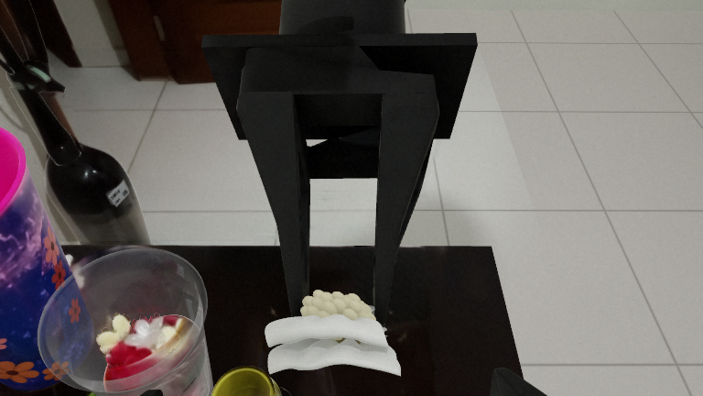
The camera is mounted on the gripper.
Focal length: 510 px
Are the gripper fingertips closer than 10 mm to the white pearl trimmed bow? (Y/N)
N.

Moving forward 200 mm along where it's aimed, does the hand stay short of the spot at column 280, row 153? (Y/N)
N.

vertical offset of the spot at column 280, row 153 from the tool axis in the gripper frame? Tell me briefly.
Roughly 31 mm up.

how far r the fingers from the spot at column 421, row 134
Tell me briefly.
approx 97 mm

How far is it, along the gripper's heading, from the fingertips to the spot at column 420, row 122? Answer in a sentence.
The spot at column 420, row 122 is 86 mm ahead.

